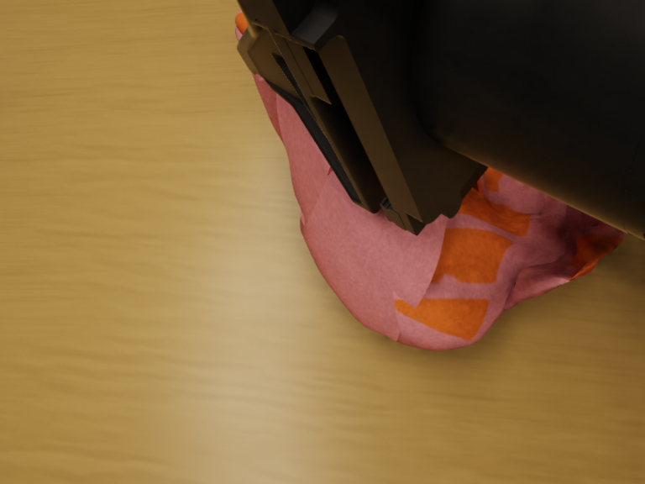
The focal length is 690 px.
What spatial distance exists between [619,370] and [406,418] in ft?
0.26

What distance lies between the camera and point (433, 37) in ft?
0.41

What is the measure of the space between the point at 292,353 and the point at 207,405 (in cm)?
3.9

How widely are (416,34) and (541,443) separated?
168 mm

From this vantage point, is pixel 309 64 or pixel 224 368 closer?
pixel 309 64

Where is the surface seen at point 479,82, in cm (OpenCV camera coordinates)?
(2.8, -2.8, 12.2)

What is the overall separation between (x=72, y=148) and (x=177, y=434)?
0.14 meters

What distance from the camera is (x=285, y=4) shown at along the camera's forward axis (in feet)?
0.36

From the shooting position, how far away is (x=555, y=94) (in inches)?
4.44

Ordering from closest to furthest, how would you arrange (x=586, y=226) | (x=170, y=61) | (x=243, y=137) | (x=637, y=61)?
(x=637, y=61) → (x=586, y=226) → (x=243, y=137) → (x=170, y=61)

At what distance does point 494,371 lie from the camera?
25.4cm

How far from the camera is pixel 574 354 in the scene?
0.25 m

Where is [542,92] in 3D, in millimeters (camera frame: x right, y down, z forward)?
(36, -25, 114)

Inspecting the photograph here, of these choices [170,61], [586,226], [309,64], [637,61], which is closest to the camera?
[637,61]

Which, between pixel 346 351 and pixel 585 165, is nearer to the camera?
pixel 585 165

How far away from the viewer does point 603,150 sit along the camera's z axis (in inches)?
4.36

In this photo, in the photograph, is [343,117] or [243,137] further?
[243,137]

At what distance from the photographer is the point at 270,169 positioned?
301 mm

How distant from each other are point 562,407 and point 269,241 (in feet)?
0.43

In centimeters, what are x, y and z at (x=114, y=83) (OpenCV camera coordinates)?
(-10.0, -7.6, 33.3)

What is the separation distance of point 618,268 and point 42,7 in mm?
306

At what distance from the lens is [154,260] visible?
29.4 centimetres

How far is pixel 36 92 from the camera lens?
1.113 ft
